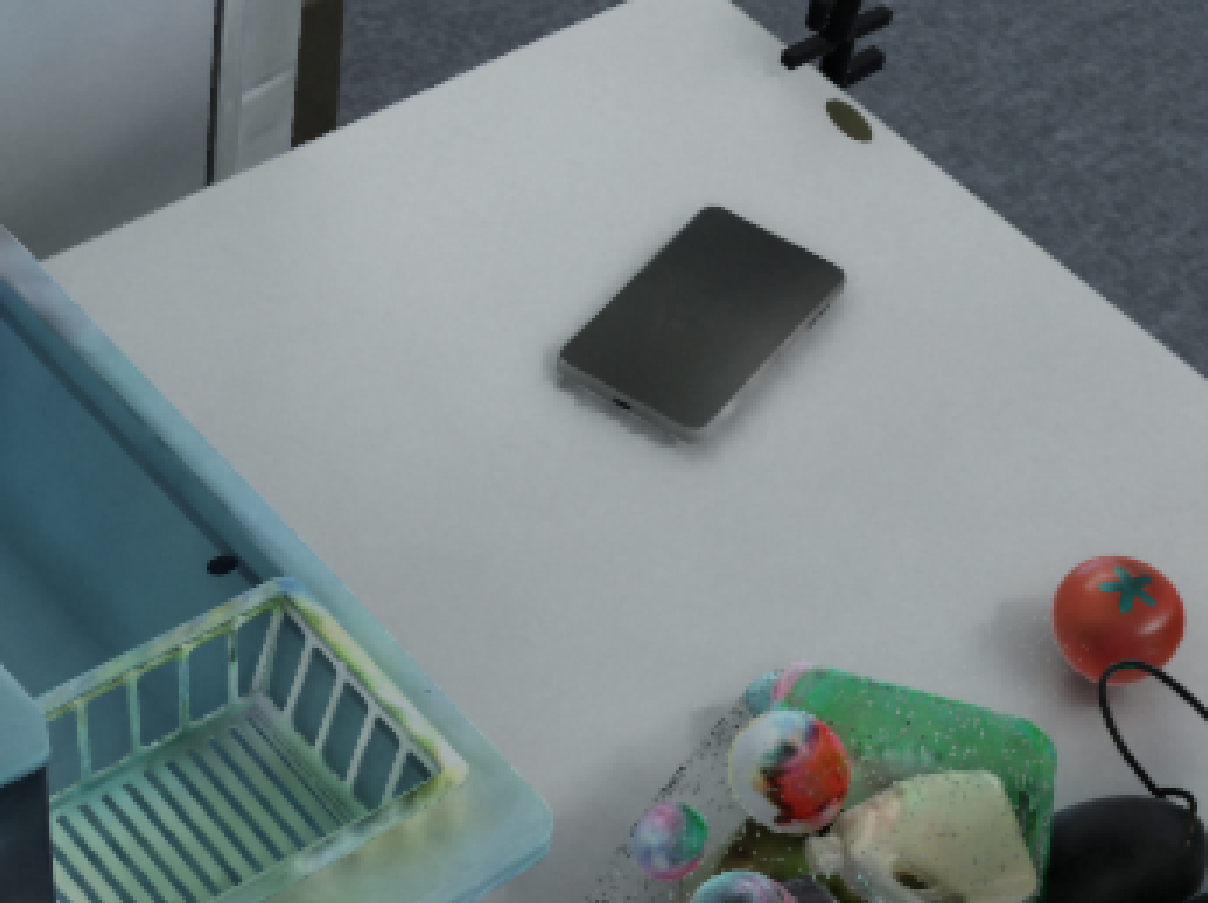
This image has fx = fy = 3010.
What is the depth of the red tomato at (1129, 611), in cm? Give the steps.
Actual size ≈ 6.0 cm
Endpoints: (1053, 628), (1183, 600)
Size in pixels = √((1183 − 1053)² + (628 − 600)²) = 133 px
Distance = focal length × actual size ÷ size in pixels = 3010 × 6.0 ÷ 133 = 135.8 cm
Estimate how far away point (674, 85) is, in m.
1.64
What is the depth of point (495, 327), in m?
1.49
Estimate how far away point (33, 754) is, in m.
0.92
